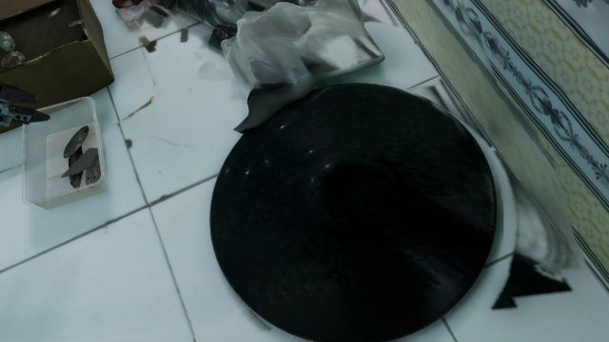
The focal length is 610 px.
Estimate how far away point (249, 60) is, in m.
0.987
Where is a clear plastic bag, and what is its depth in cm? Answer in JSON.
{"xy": [282, 68], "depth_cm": 99.8}
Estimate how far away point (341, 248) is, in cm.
85.2
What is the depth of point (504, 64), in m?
0.835
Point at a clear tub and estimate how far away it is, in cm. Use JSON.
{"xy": [39, 159], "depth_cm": 102.1}
